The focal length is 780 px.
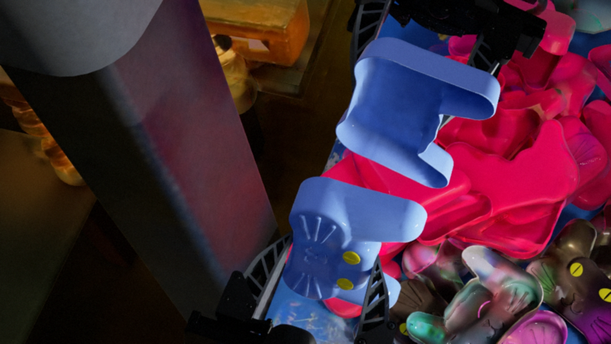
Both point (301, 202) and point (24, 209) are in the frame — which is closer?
point (301, 202)

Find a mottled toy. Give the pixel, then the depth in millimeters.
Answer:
(524, 291), 755 millimeters

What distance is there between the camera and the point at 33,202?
1173 mm

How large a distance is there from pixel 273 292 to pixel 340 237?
0.435 m

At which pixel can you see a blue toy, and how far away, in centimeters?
[386, 69], 49.2 centimeters

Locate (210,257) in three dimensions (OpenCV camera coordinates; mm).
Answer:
(-88, 79, 726)

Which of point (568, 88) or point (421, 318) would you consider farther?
point (568, 88)

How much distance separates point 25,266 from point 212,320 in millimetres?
708

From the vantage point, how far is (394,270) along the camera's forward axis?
2.628ft

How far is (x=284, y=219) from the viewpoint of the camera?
1.421 meters

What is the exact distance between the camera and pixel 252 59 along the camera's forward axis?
1.028m

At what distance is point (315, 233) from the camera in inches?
20.14

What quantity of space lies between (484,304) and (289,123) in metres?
0.833

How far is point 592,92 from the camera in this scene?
0.881 m

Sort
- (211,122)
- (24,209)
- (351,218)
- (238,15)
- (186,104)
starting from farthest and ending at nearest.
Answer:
(24,209) → (238,15) → (211,122) → (186,104) → (351,218)

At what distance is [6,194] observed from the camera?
118.7 centimetres

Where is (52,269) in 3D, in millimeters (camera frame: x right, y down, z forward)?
(-360, 139, 1114)

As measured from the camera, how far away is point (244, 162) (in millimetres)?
745

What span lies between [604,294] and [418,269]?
0.177 m
